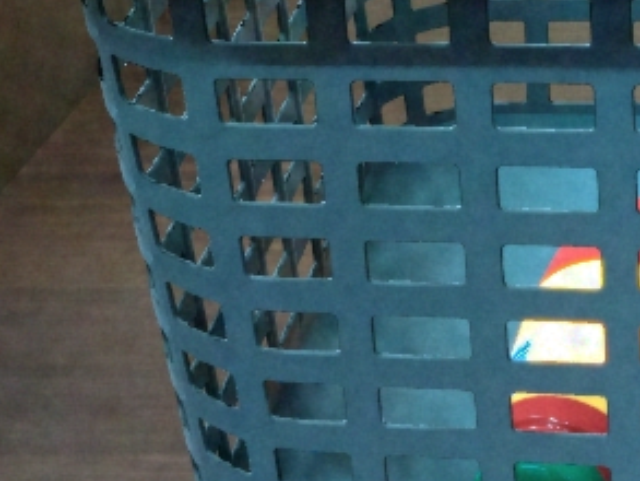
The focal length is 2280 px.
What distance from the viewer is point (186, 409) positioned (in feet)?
2.112

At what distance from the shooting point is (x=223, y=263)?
1.940ft

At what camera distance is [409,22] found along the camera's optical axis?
0.933 metres

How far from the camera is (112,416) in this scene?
0.847m

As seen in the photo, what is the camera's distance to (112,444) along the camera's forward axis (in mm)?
829

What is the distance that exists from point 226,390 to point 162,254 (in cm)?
11.9

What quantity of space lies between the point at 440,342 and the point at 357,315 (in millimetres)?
239

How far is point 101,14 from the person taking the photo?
0.574 m

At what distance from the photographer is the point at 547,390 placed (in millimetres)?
590

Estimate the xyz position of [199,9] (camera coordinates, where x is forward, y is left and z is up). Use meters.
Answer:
(0.550, 0.029, 0.056)

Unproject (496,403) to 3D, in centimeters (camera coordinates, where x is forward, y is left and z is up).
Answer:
(59.5, -4.6, -4.2)

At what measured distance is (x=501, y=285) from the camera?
0.575 meters

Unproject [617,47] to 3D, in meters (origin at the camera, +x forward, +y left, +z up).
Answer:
(0.533, -0.070, 0.045)

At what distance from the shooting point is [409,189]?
0.938m
